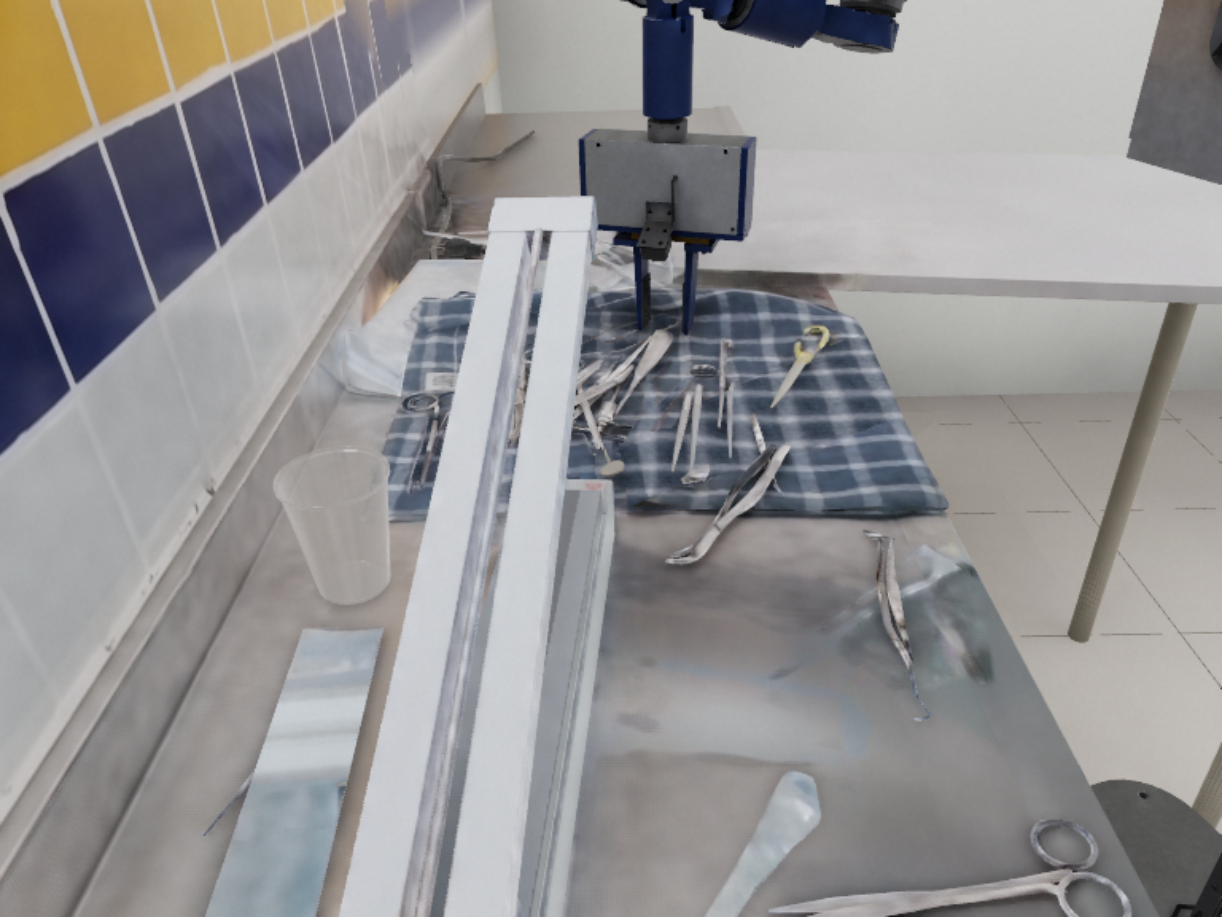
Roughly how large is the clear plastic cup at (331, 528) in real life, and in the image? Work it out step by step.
Real size ~ 9.9 cm
Edges: (331, 447), (331, 601)
Apparent size = 601 - 447 = 154 px
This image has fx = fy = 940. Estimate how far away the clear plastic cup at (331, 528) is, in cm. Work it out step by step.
Depth = focal length * real size / apparent size = 940 * 9.9 / 154 = 60.4 cm
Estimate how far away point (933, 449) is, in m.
2.447
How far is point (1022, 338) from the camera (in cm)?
260.0
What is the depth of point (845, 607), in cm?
59.5
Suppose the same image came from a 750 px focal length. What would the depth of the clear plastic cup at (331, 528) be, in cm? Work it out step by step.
Depth = focal length * real size / apparent size = 750 * 9.9 / 154 = 48.2 cm
